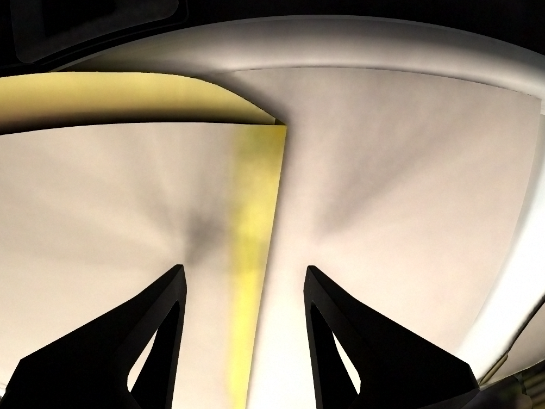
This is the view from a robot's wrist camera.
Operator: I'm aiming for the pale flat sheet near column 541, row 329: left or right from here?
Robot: Right
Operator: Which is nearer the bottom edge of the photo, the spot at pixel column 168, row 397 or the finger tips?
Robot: The spot at pixel column 168, row 397
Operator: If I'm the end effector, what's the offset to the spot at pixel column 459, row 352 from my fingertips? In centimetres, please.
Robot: Right 19 centimeters, then down 12 centimeters, then forward 2 centimeters
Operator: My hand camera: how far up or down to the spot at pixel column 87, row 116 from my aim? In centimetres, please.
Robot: Up 7 centimeters
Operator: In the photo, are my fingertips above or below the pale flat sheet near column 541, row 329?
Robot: Above
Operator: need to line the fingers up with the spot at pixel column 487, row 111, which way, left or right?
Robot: Right
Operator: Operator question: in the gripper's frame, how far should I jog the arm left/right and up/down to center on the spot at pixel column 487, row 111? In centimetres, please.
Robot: Right 11 centimeters, then up 7 centimeters
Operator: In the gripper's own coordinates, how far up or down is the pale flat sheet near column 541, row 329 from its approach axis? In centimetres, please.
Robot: Down 11 centimeters
